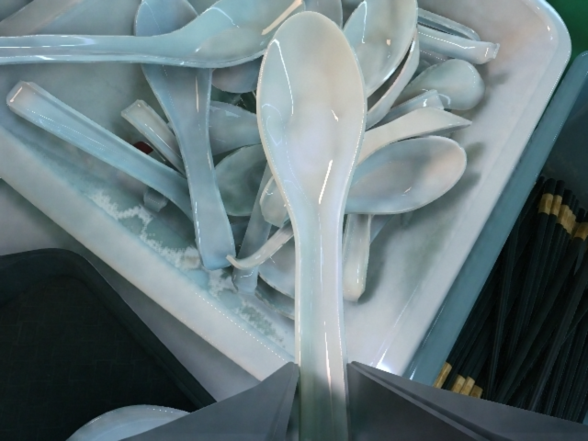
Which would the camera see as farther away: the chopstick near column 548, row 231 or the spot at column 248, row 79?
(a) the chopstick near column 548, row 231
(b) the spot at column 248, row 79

a

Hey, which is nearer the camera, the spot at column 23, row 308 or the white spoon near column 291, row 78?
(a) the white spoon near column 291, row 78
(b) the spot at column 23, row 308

a

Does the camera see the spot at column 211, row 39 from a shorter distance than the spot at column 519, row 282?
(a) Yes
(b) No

a

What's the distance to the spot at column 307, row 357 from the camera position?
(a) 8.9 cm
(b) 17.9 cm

a

